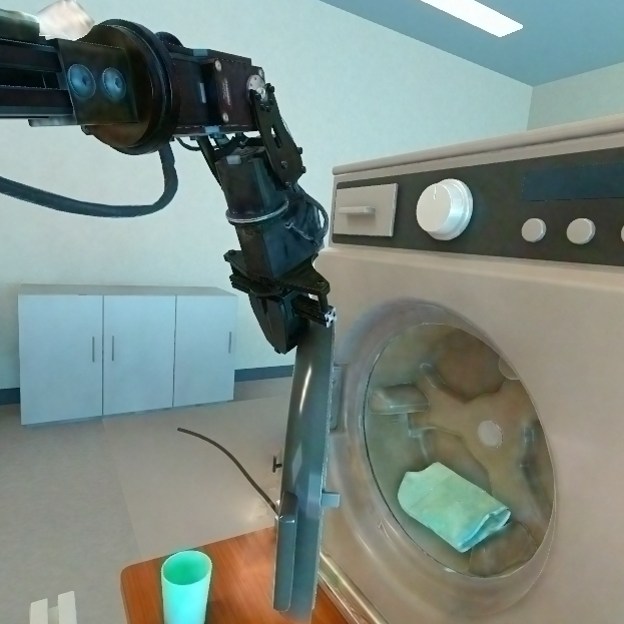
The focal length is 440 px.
[request] Of the turquoise cup @ 191,600 and the washing machine dial @ 444,201, which has the smaller depth?
Options: the washing machine dial | the turquoise cup
[reply] the washing machine dial
[request] What distance separates the light turquoise folded cloth @ 468,507 from the camera?
Options: 49.8 inches | 16.9 inches | 34.7 inches | 24.2 inches
[reply] 16.9 inches
[request] Taking depth into account, what's the distance between the grey washing machine soap drawer @ 374,206 and the light turquoise folded cloth @ 468,507?
Options: 2.8 inches | 12.2 inches | 5.9 inches | 1.4 inches
[reply] 12.2 inches
[request] Tell me the distance from the viewpoint to the grey washing machine soap drawer @ 374,206.
Options: 26.9 inches | 11.8 inches | 17.8 inches | 40.7 inches
[reply] 17.8 inches
[request] I need to know if the point at 578,327 is closer than 25 inches to the camera.
Options: Yes | No
[reply] Yes
[request] How far is the washing machine dial @ 444,201 from the grey washing machine door @ 291,531?
Options: 6.6 inches | 16.3 inches | 10.4 inches
[reply] 10.4 inches
[request] Who's farther from the camera here, the grey washing machine door @ 291,531 or the point at 141,575?
Options: the grey washing machine door @ 291,531 | the point at 141,575
[reply] the point at 141,575
[request] From the camera's point of view, how much farther is the point at 386,223 than the point at 174,96?
Options: 10.5 inches | 28.4 inches | 46.7 inches | 17.2 inches
[reply] 10.5 inches
